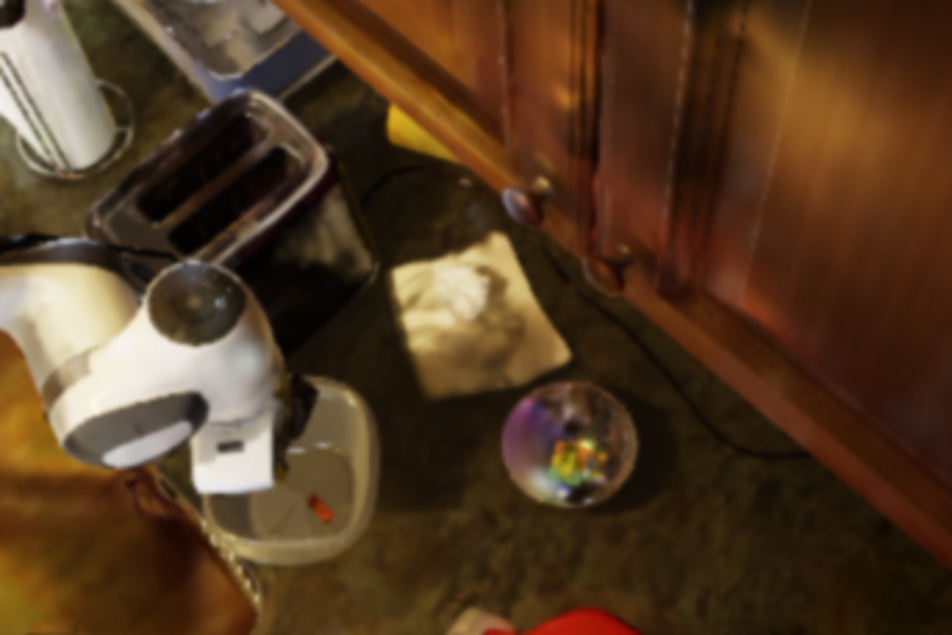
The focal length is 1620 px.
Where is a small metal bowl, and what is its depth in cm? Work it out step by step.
Position in the image: (570, 414)
Opposite edges: (503, 446), (637, 446)
Apparent size = 637 - 503 = 134 px
True size ≈ 12.2 cm
Depth = focal length * true size / apparent size = 1620 * 12.2 / 134 = 147.5 cm
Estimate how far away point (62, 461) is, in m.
2.55
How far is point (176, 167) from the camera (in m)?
1.48
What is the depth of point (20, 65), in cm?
153.9
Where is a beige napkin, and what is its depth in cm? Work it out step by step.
Position in the image: (439, 339)
Opposite edges: (402, 349), (534, 296)
Apparent size = sqrt((534 - 402)^2 + (349 - 296)^2) = 142 px
True size ≈ 13.9 cm
Depth = focal length * true size / apparent size = 1620 * 13.9 / 142 = 158.6 cm
